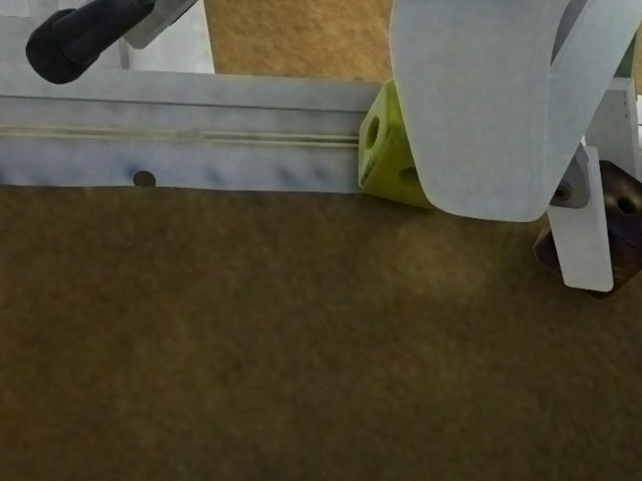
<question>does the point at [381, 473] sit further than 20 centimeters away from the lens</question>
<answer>Yep.</answer>
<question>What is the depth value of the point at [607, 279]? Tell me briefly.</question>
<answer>Roughly 44.9 centimeters.</answer>
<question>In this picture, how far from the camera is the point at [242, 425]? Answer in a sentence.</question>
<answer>It's 40.6 centimeters away.</answer>
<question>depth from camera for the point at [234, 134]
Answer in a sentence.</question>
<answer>The depth is 47.1 centimeters.</answer>
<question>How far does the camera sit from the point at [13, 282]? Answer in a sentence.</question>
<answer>The depth is 40.4 centimeters.</answer>
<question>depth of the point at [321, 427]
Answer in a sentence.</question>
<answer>I'd say 41.6 centimeters.</answer>
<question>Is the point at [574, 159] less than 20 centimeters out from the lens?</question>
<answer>Nope.</answer>
